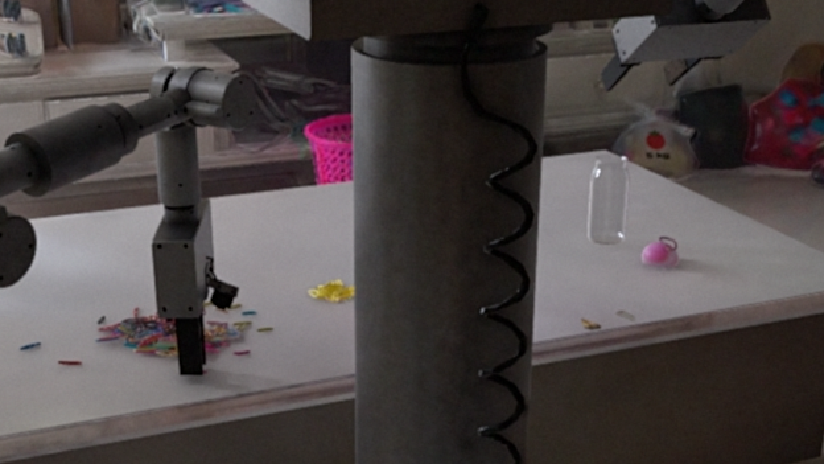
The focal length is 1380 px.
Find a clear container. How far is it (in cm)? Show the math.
Pixel: (601, 197)
Edges: (605, 244), (612, 154)
Span in the image = √((612 − 605)² + (244 − 154)²) = 90 px
True span ≈ 12.4 cm
Distance from the camera = focal length × true span ÷ span in the image = 1380 × 12.4 ÷ 90 = 190.1 cm
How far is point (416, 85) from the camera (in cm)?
104.4
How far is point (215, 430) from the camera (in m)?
1.53
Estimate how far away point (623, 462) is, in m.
1.79
